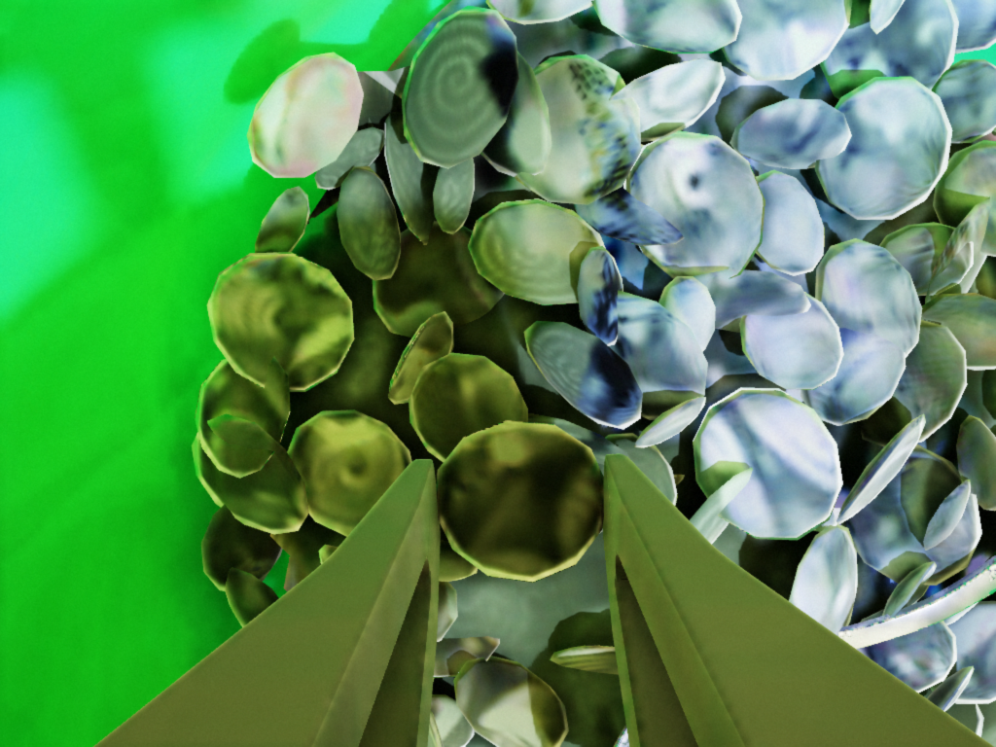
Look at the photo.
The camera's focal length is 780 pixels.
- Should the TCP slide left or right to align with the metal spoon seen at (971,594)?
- Right, I think.
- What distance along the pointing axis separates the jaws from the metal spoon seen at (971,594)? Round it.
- 1cm more.
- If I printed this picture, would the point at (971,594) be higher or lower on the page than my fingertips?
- The point at (971,594) is lower in the picture.
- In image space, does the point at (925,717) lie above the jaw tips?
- No.
